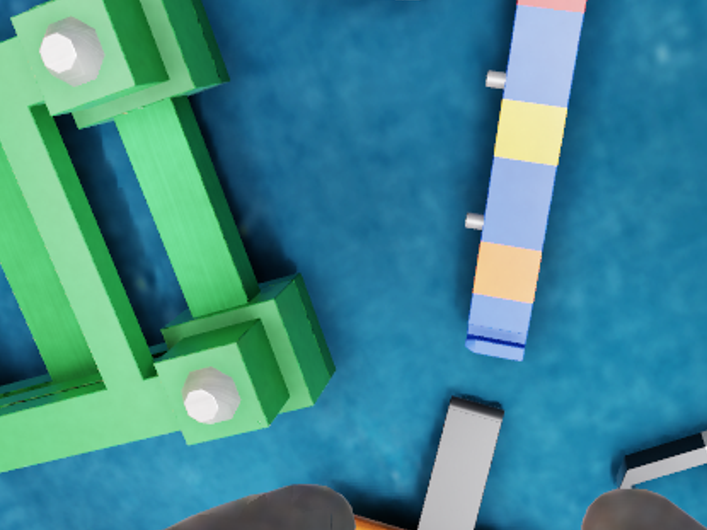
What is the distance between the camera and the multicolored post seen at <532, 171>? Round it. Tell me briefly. 26 centimetres or so.
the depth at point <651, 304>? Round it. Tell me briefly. Roughly 28 centimetres.
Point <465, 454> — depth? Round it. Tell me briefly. It's roughly 30 centimetres from the lens.
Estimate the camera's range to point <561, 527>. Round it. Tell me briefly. Looks like 31 centimetres.
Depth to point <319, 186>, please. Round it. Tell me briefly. 30 centimetres.
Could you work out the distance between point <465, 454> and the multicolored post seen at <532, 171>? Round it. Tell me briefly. Estimated: 11 centimetres.
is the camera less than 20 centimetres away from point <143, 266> no
